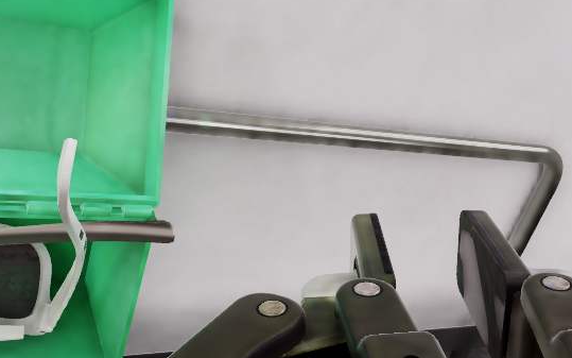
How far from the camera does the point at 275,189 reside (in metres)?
0.320

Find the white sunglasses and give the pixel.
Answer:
(10, 282)

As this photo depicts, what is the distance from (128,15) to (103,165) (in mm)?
53

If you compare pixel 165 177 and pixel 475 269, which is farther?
pixel 165 177

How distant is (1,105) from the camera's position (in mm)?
221

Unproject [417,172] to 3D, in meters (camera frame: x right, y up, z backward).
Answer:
(0.070, 0.003, -0.352)

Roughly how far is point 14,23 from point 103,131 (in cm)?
4.5

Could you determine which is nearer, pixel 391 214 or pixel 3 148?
pixel 3 148

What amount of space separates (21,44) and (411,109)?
0.601 feet

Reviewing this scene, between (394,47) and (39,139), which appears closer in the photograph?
(39,139)

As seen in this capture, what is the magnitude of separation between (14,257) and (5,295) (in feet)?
0.049

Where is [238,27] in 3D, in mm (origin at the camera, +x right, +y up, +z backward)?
(-19, 61, -269)

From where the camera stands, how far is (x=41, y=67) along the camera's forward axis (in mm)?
226

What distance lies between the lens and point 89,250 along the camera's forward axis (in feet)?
0.963

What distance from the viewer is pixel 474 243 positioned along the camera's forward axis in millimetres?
154

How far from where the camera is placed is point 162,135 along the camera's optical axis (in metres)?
0.221

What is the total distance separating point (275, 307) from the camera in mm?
119

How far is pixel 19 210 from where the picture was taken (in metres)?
0.201
